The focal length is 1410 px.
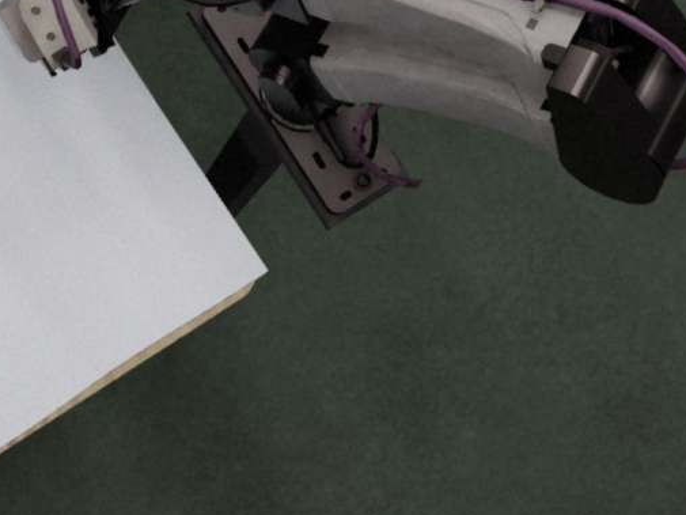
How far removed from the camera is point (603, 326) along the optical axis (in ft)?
6.079

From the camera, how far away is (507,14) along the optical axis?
82.2 centimetres

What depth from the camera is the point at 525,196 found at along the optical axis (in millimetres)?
1857

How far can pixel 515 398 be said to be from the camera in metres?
1.810

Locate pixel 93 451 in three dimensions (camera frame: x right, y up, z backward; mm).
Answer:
(-296, -230, -1678)

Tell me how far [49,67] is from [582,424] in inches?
42.66

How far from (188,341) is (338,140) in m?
0.655

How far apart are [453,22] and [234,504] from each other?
3.256 ft

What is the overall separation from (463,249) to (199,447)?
0.421 meters

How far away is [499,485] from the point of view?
1787 millimetres

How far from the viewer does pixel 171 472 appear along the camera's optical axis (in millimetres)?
1696

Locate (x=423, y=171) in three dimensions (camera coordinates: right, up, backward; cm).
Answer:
(10.3, 11.0, -183.0)

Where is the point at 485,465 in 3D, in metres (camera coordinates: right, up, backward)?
(0.174, -0.255, -1.787)

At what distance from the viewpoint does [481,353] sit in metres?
1.809

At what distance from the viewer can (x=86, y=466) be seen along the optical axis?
167.3 centimetres

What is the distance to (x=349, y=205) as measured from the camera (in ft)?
3.679

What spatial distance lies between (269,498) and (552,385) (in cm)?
38.8
